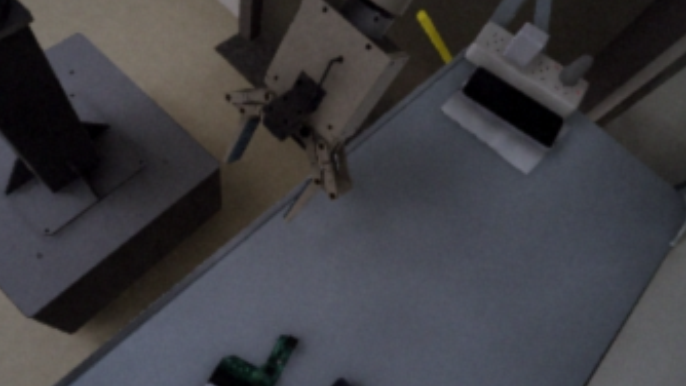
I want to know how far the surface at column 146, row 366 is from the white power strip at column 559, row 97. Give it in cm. About 63.8 cm.
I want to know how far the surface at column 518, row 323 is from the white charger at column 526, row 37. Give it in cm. About 38.1 cm.
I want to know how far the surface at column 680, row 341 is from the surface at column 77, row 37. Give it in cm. About 127.4 cm.
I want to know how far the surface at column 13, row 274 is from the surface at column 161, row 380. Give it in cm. About 60.3 cm.
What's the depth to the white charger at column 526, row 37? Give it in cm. About 63.4 cm.
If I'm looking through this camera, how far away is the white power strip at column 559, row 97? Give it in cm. About 66.3 cm.
